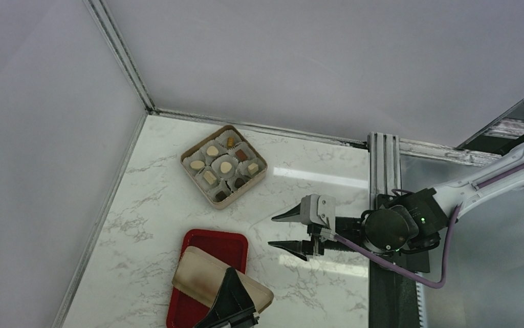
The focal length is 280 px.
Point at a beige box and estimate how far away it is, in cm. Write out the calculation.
Position in the image: (259, 177)
Edge pixels: (204, 138), (246, 192)
Size in the image = sqrt((246 - 204)^2 + (192 - 138)^2) = 68 px
Real size: about 19.9 cm
Depth = focal length * real size / size in the image = 280 * 19.9 / 68 = 81.9 cm
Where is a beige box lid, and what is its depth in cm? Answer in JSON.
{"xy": [194, 266], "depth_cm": 56.4}
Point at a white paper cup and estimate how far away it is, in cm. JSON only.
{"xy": [222, 139], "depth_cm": 87.3}
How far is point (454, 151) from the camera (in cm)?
89.9
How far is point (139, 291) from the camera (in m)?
0.691
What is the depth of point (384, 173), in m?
0.858
